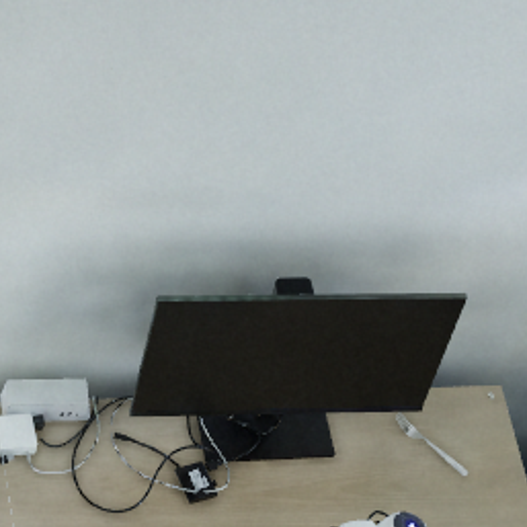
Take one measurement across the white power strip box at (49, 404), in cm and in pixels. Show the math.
Actual size: about 17.9 cm
Edges: (2, 404), (88, 404)
Size in pixels = 88 - 2 = 86 px
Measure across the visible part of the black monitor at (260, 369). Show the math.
Actual size: about 61.6 cm
Edges: (139, 369), (436, 369)
Size in pixels = 436 - 139 = 297 px
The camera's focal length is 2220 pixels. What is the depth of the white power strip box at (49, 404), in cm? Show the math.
Depth = focal length * actual size / size in pixels = 2220 * 17.9 / 86 = 462.1 cm
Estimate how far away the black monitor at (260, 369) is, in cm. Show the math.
Depth = focal length * actual size / size in pixels = 2220 * 61.6 / 297 = 460.4 cm
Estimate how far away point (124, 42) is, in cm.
386.7
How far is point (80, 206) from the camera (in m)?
4.236
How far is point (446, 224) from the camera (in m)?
4.436
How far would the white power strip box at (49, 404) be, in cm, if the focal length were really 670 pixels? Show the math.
Depth = focal length * actual size / size in pixels = 670 * 17.9 / 86 = 139.5 cm
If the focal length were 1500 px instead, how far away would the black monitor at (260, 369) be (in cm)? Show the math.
Depth = focal length * actual size / size in pixels = 1500 * 61.6 / 297 = 311.1 cm
